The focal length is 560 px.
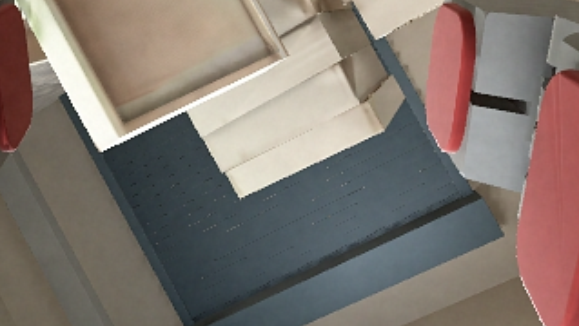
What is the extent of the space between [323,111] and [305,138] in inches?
1.54

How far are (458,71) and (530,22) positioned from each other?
0.017 meters

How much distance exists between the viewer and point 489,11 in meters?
0.109

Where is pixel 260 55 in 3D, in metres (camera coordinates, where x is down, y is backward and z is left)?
(-0.103, -0.526, 0.028)

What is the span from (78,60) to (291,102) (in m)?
0.300

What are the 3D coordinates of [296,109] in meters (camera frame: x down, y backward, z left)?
(-0.063, -0.651, -0.006)

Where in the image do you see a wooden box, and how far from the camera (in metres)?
(176, 24), 0.473 metres

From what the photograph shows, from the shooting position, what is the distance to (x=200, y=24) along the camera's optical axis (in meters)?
0.490

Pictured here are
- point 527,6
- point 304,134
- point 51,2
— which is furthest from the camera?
point 304,134

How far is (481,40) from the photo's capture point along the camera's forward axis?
4.37 inches

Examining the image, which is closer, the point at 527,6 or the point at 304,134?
the point at 527,6

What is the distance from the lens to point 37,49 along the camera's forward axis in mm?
629

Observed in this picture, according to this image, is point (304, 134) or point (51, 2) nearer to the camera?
point (51, 2)

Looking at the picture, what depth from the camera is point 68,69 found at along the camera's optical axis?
1.341 feet

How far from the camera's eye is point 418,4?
60.3 centimetres

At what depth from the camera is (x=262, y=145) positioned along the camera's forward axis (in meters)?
0.678

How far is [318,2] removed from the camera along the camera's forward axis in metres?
0.636

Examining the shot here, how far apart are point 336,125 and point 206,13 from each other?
214 mm
